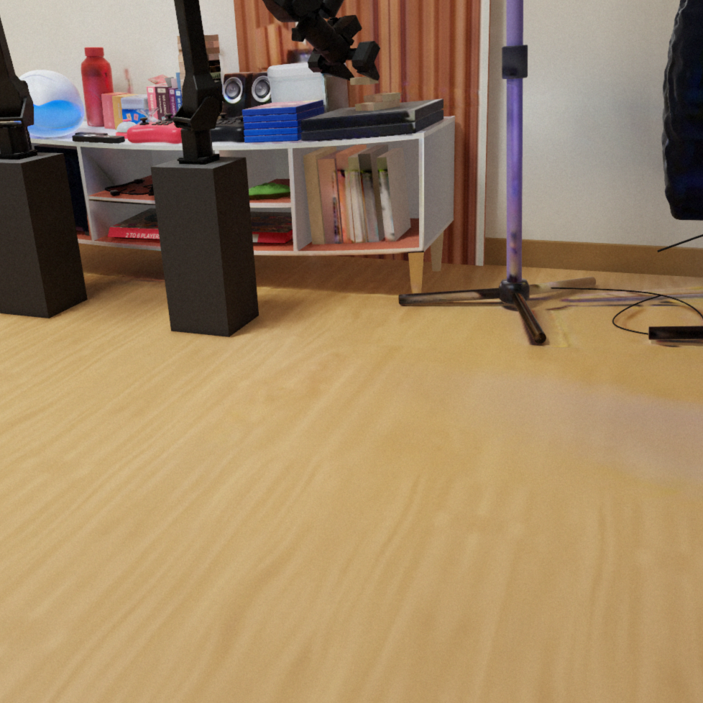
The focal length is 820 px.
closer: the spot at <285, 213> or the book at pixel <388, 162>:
the book at pixel <388, 162>
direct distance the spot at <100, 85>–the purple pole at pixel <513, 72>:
1.17 metres
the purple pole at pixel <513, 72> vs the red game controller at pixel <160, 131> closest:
the purple pole
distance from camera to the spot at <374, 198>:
1.89 metres
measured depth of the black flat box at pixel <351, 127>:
1.79 metres
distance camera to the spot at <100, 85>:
2.23 metres
